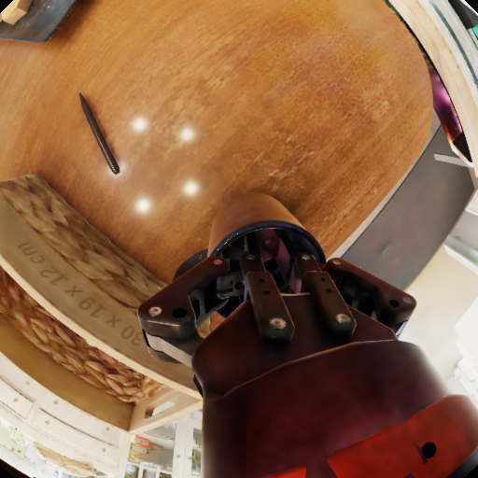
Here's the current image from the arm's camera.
- The dark pen: still ahead of the fingertips after they advance 80 millimeters in the direction they face?
- No.
- how much do i slide the jaws over and up or down so they're lined up on the dark pen
- Left 158 millimeters, then up 105 millimeters.
